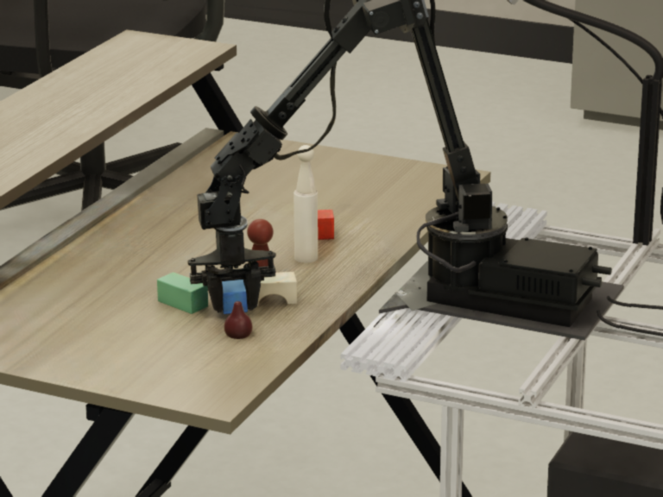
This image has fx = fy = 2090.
Q: What depth does the camera see the pale cylinder located at 306,244 at?
A: Close to 8.5 ft.
Q: So how far away from us is the pale pawn located at 307,187 in this picture?
A: About 8.4 ft.
Q: Depth of point 182,376 from the viewer?
A: Estimated at 7.6 ft.
